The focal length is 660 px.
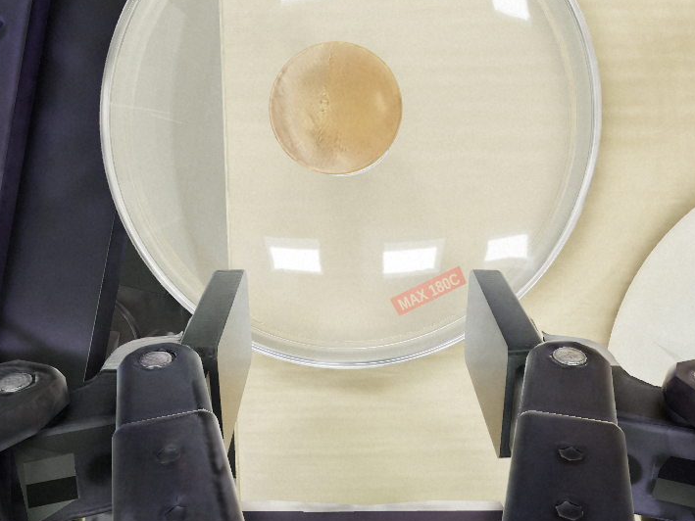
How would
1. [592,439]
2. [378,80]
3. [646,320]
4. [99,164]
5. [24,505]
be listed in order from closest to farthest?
[592,439], [24,505], [378,80], [646,320], [99,164]

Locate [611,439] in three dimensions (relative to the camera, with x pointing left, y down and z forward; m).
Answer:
(-0.028, 0.019, 0.071)

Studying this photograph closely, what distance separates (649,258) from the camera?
0.23 m

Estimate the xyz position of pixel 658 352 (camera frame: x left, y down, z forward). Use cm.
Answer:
(-8.9, 2.6, 19.0)

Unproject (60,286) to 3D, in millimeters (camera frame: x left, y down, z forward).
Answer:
(121, 11, 278)

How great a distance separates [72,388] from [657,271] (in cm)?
18.1

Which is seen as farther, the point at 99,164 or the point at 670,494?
the point at 99,164

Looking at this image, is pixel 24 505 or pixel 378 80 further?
pixel 378 80

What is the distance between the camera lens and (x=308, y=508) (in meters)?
0.07

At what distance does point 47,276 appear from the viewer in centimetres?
27.8

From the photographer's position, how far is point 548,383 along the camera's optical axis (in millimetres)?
90

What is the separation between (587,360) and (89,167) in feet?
0.76

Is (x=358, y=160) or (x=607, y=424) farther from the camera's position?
(x=358, y=160)

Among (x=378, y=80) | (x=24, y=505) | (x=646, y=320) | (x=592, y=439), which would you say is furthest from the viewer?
(x=646, y=320)

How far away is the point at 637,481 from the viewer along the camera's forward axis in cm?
9.4

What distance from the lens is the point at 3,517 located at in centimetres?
9.4

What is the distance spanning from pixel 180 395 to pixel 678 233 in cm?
18.5

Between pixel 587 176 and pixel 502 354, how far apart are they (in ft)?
0.43

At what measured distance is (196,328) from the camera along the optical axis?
0.367 feet

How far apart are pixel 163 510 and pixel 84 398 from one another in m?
0.04

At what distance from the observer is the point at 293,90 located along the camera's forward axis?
177 millimetres

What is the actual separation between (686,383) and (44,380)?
0.09m

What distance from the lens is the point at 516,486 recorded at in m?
0.07
